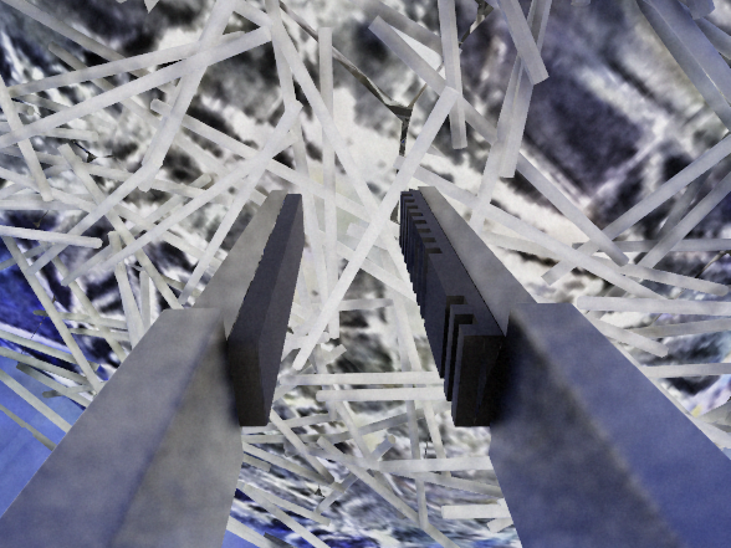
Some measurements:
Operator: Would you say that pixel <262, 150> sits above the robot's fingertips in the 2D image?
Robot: Yes.
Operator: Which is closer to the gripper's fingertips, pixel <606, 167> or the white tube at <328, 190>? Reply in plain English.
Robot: Between pixel <606, 167> and the white tube at <328, 190>, the end effector is closest to the white tube at <328, 190>.
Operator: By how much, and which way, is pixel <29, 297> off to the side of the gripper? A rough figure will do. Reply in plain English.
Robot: The arm's lateral step to align the jaws with pixel <29, 297> is 0.18 metres to the left.
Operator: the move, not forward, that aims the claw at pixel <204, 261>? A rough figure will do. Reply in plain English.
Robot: Getting the TCP in line with pixel <204, 261> takes 0.06 metres to the left and 0.05 metres down.
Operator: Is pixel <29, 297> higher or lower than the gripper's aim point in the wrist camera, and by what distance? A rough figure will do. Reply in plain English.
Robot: According to the wrist camera, pixel <29, 297> sits relative to the claw's center line at 0.09 metres down.
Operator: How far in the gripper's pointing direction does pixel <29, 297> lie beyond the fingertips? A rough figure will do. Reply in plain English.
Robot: Along the tool axis, pixel <29, 297> sits beyond the tool tip by 0.12 metres.
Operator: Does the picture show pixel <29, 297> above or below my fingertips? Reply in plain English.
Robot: Pixel <29, 297> appears below the fingertips in the picture.
